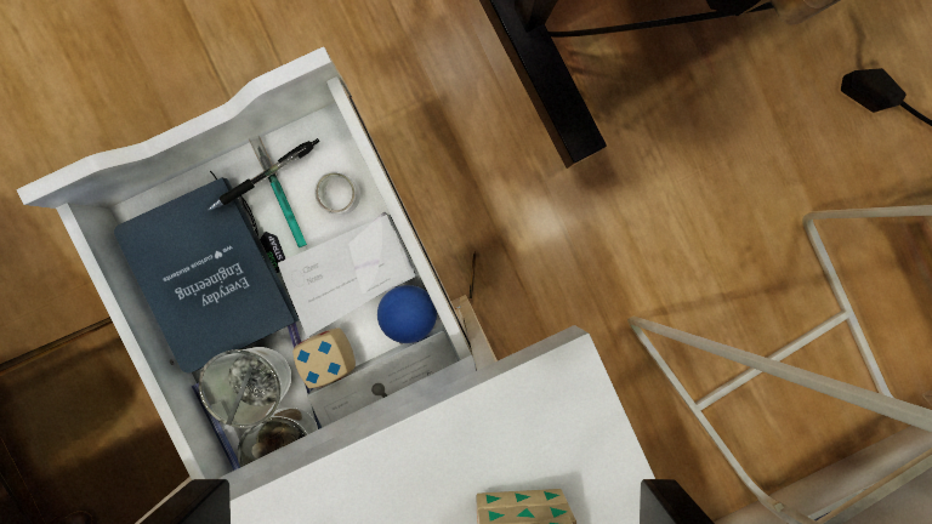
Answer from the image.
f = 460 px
Guess how far the black gel pen at pixel x=299, y=151 is from the lens.
1) 44.8 inches
2) 97.4 inches
3) 211.9 inches
4) 20.6 inches

4) 20.6 inches

how far apart the white stationery at pixel x=314, y=302 and the black gel pen at pixel x=299, y=151
1) 14.7 inches
2) 3.2 inches
3) 1.5 inches
4) 6.8 inches

4) 6.8 inches

So how far away from us is the small wooden cube at pixel x=327, y=368 in this picture?
1) 39.7 inches
2) 9.3 inches
3) 19.2 inches

3) 19.2 inches

To pick up the small wooden cube at pixel x=327, y=368, how wide is it across?
1) 3.5 inches
2) 2.4 inches

2) 2.4 inches

Please tell me the depth of the dark blue book as seen from the camera.
1) 20.0 inches
2) 36.2 inches
3) 11.0 inches
4) 65.6 inches

1) 20.0 inches

